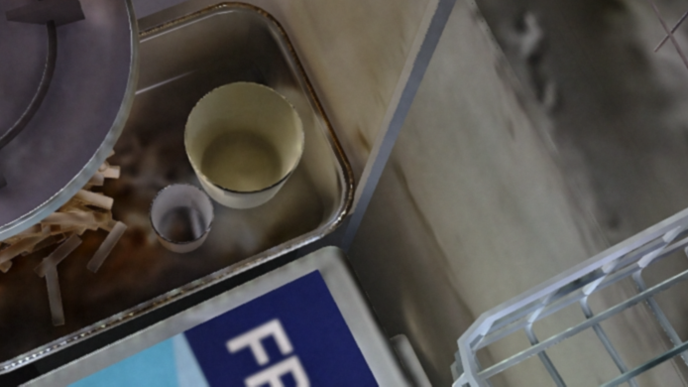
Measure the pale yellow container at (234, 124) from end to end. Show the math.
True span ≈ 8.2 cm
Edge pixels: (201, 183), (286, 98)
Apparent span = √((286 - 201)² + (183 - 98)²) = 120 px
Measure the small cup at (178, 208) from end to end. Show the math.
True span ≈ 4.9 cm
Edge pixels: (167, 186), (198, 247)
Apparent span = √((198 - 167)² + (247 - 186)²) = 68 px
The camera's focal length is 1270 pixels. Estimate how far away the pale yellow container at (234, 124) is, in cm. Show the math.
Distance from the camera = focal length × true span / apparent span = 1270 × 8.2 / 120 = 86.8 cm
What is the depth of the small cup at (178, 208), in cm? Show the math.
Distance from the camera = focal length × true span / apparent span = 1270 × 4.9 / 68 = 91.5 cm
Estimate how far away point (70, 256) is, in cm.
88.7
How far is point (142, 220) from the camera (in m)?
0.902
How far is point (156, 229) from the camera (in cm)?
86.0
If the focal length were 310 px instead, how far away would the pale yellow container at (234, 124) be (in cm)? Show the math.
Distance from the camera = focal length × true span / apparent span = 310 × 8.2 / 120 = 21.2 cm
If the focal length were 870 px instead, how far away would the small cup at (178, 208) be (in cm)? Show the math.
Distance from the camera = focal length × true span / apparent span = 870 × 4.9 / 68 = 62.7 cm
